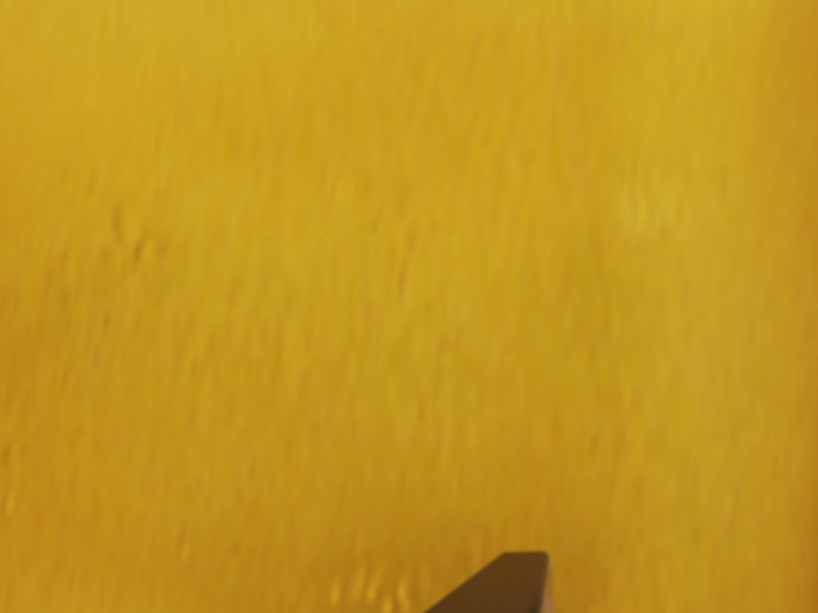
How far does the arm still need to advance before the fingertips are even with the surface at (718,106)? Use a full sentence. The surface at (718,106) lies ahead of the gripper tips, along the gripper axis, by 8.3 cm.
